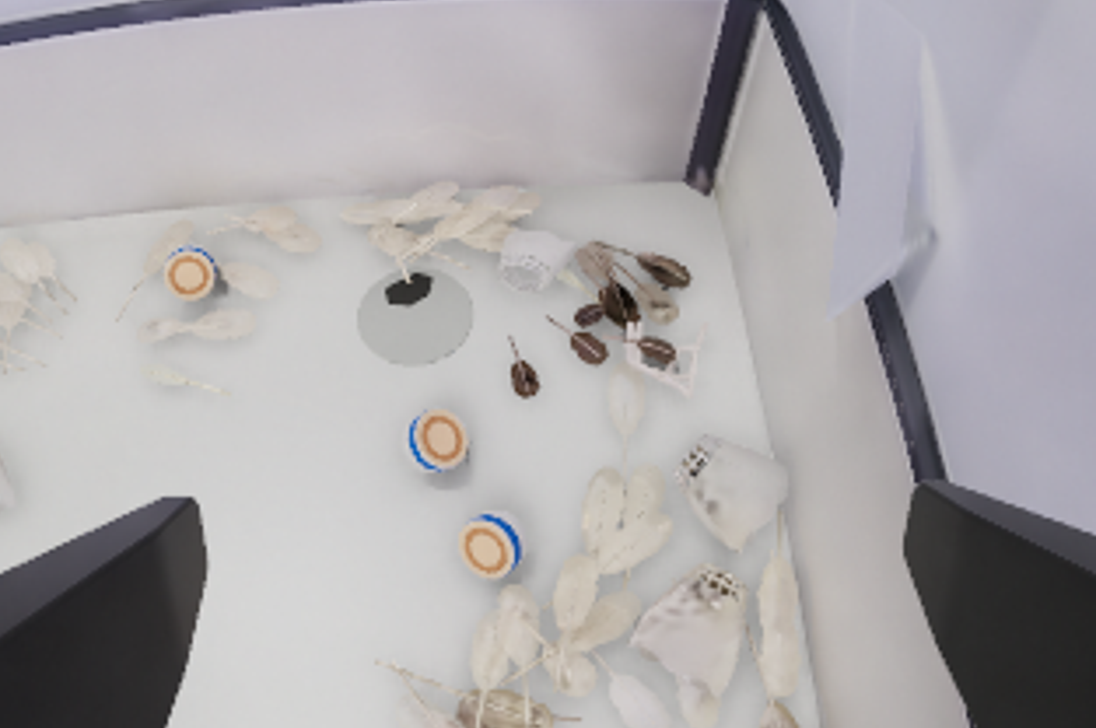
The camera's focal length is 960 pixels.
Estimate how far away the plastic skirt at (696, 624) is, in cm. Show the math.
True span: about 4.7 cm
Opposite edges: (673, 671), (723, 571)
Span in pixels = sqrt((723 - 673)^2 + (671 - 571)^2) = 112 px
Distance = focal length * true span / span in pixels = 960 * 4.7 / 112 = 40.3 cm
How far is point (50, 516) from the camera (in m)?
0.409
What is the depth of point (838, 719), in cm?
34.9
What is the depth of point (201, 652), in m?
0.382
